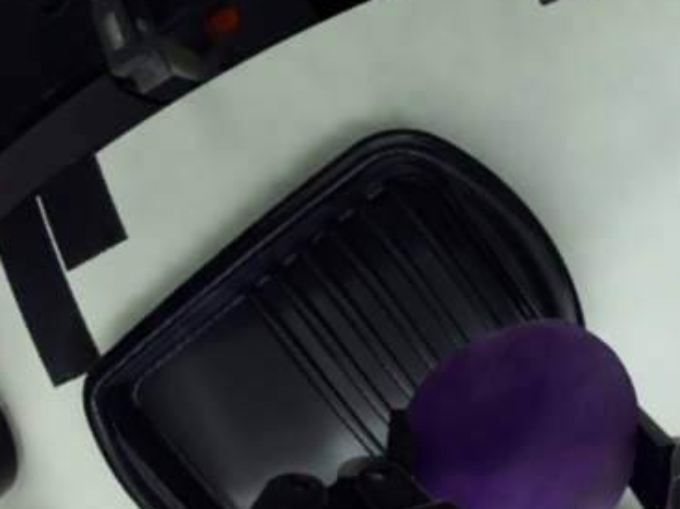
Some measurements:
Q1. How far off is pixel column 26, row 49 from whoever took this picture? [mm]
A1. 240 millimeters

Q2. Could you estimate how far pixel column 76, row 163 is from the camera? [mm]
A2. 261 millimeters

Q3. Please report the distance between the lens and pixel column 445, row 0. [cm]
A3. 22.0 centimeters

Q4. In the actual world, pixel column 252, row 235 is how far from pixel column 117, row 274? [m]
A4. 0.101 meters

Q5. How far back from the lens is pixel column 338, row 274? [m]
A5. 0.243 meters

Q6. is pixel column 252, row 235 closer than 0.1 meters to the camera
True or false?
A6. false

